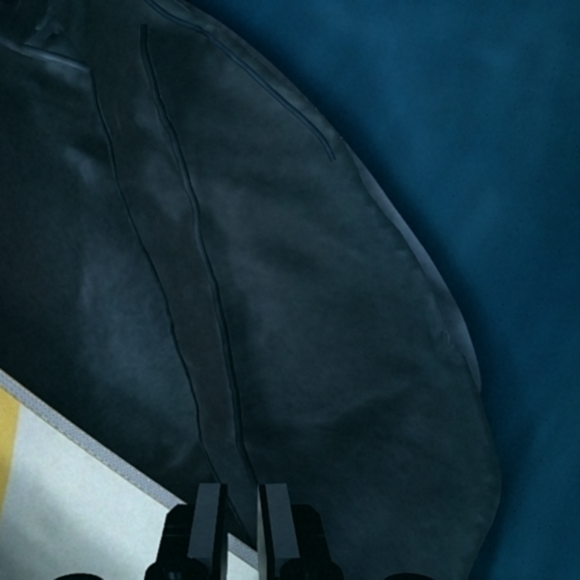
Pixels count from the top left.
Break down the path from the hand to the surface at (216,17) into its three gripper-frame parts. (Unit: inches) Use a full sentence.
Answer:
The TCP reaches the surface at (216,17) after a tool-frame translation of 0.3 inches left, 4.8 inches up and 2.8 inches forward.
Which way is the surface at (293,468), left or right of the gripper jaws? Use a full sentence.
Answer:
Relative to my fingers, the surface at (293,468) is on my right.
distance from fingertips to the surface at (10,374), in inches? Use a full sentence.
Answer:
Right now, the surface at (10,374) is 5.6 inches from the gripper tips.
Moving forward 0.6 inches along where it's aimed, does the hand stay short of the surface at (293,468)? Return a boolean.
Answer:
True
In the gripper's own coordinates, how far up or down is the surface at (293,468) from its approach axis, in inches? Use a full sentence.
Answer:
To line the gripper up with the surface at (293,468) in its own frame, it must move 0.2 inches up.
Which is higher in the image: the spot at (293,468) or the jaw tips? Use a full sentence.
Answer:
The spot at (293,468) is higher in the image.
